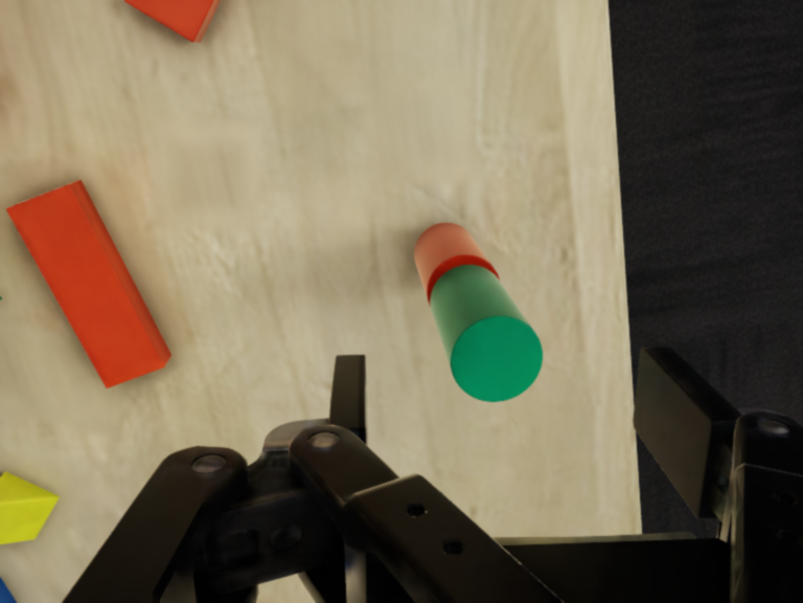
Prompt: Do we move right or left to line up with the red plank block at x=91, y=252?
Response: Going by the photo, left.

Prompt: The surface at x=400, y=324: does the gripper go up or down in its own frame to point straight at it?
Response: Shift down.

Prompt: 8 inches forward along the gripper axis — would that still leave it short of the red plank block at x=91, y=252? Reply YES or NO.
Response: NO

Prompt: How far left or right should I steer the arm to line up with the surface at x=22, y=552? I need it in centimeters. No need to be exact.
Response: 21 centimeters to the left or so.

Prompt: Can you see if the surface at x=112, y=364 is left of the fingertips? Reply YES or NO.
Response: YES

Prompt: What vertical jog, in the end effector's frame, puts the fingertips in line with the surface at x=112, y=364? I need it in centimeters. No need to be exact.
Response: Move the gripper 6 centimeters down.

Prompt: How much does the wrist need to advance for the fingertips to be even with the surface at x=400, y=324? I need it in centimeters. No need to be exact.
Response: Around 17 centimeters forward.

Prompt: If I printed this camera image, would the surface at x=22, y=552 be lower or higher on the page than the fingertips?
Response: In the camera image, the surface at x=22, y=552 appears lower than the fingertips.

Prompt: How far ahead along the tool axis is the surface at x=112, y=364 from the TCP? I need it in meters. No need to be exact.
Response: Approximately 0.15 meters.

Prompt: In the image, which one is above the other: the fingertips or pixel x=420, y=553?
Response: The fingertips appear above pixel x=420, y=553 in the image.

